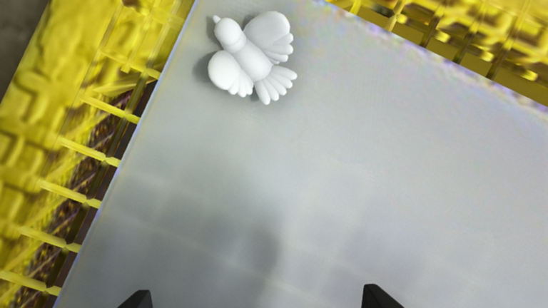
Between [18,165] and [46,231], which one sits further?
[46,231]

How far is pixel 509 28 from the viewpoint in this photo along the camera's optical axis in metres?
0.141

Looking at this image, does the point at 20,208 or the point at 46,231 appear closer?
the point at 20,208

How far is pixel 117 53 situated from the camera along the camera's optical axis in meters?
0.138

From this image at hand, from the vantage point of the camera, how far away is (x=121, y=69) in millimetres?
139

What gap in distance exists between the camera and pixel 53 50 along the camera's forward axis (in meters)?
0.136

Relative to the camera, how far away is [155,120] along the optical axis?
14.0cm

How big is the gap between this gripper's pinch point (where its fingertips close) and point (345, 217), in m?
0.053

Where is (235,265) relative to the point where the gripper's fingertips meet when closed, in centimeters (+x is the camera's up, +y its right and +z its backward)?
(0.0, -0.9, -4.0)

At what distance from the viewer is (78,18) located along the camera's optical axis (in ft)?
0.448

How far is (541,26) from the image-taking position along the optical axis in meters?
0.140

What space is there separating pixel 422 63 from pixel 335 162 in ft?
0.146

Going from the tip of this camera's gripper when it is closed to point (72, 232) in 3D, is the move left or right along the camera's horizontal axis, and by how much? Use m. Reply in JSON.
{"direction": "left", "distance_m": 0.064}

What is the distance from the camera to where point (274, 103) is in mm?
145

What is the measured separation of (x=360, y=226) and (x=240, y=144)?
0.168ft

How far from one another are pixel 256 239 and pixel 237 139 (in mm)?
36

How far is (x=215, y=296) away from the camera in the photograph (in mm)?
145

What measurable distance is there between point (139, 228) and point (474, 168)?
118mm

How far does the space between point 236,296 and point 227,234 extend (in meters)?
0.022

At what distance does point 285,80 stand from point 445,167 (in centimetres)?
6.4

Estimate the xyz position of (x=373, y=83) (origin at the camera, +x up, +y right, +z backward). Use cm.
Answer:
(2.4, 3.4, -14.3)

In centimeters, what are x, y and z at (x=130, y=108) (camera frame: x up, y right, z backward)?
(1.6, -4.9, -14.0)

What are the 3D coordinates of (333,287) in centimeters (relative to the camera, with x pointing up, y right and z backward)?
(-4.7, 2.1, -14.7)
